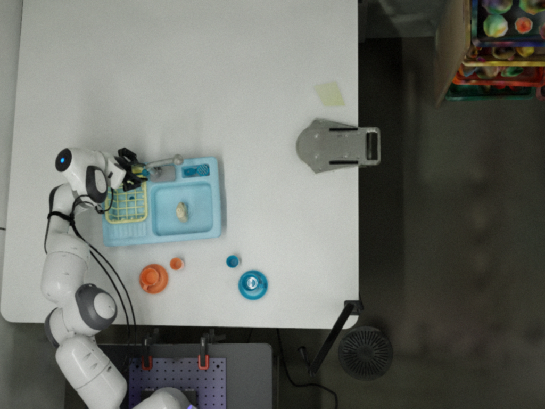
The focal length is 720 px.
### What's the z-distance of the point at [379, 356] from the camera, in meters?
2.93 m

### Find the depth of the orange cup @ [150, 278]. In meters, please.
2.39 m

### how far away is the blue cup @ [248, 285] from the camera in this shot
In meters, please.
2.36 m

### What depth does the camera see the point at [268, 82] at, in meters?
2.46 m

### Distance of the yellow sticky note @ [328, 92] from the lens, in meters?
2.43 m

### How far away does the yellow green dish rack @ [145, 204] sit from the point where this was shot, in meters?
2.33 m

